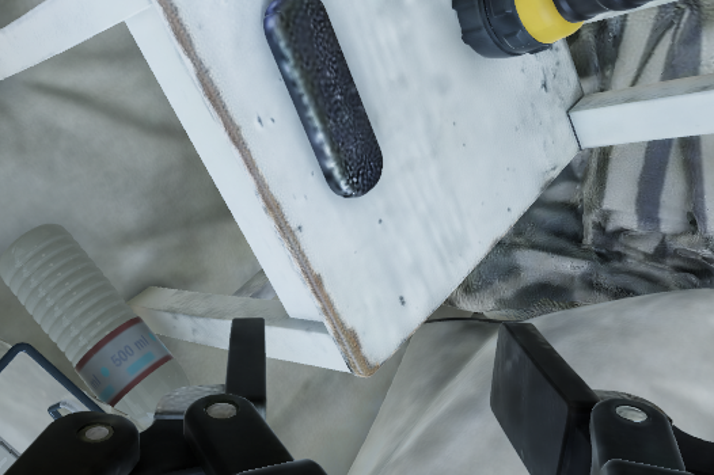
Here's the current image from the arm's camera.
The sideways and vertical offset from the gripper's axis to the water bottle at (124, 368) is 0.119 m to the left and 0.172 m down.
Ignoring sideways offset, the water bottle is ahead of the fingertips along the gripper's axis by 0.336 m.
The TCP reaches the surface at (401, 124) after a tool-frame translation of 0.061 m to the right, 0.009 m up and 0.285 m forward.
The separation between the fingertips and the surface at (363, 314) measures 0.255 m.
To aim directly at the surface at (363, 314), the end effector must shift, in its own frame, down.
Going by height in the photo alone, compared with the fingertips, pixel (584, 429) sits lower.
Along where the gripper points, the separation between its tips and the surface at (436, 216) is 0.286 m.
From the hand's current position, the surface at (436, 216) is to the right.
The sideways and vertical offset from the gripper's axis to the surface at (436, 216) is 0.086 m to the right and 0.048 m down.
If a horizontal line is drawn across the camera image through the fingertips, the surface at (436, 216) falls above it.
